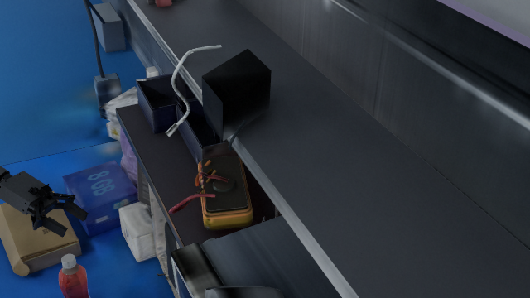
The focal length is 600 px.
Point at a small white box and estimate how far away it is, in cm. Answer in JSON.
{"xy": [138, 217], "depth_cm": 165.6}
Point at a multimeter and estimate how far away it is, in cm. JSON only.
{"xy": [229, 185], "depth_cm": 109.3}
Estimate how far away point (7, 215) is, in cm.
169.4
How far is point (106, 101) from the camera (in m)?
2.254
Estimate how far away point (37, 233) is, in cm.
164.6
